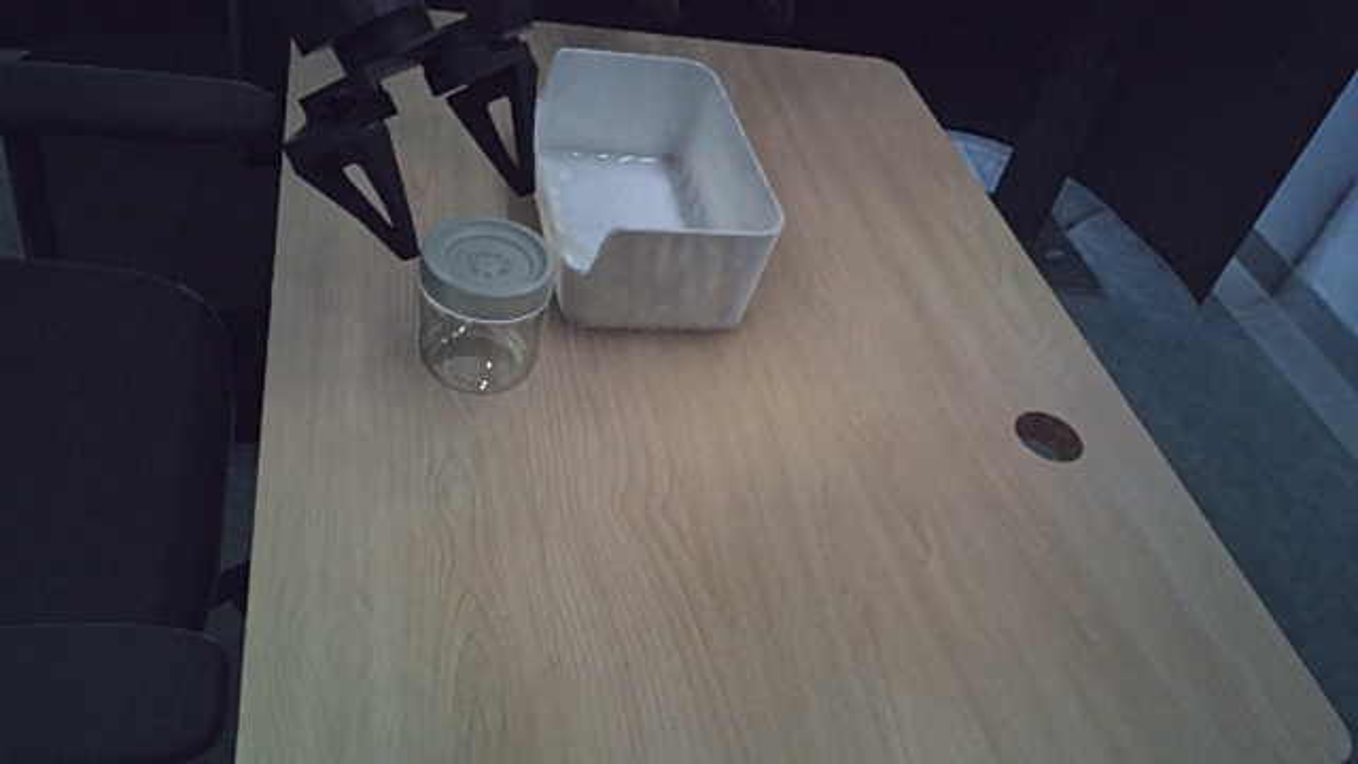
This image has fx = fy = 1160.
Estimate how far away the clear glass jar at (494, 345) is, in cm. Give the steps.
Actual size ~ 7.4 cm
Edges: (416, 335), (538, 352)
Size in pixels = sqrt((538 - 416)**2 + (352 - 335)**2) = 123 px
Depth = focal length * actual size / size in pixels = 1160 * 7.4 / 123 = 69.8 cm
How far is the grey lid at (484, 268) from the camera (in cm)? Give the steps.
Actual size ~ 7.9 cm
Edges: (418, 268), (555, 268)
Size in pixels = 555 - 418 = 137 px
Depth = focal length * actual size / size in pixels = 1160 * 7.9 / 137 = 66.9 cm
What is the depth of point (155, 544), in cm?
78.1
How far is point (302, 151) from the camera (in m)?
0.624
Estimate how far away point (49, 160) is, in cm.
135.4
